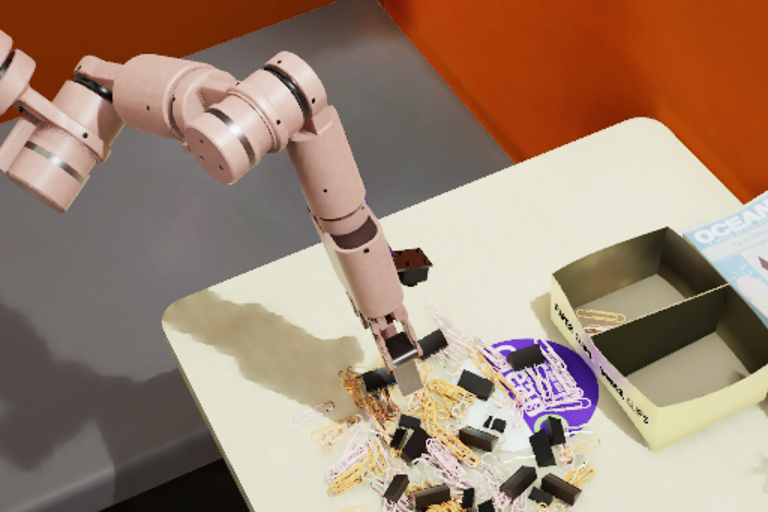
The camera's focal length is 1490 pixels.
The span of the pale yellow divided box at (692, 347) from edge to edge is 19 cm.
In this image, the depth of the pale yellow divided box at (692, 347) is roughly 141 cm.
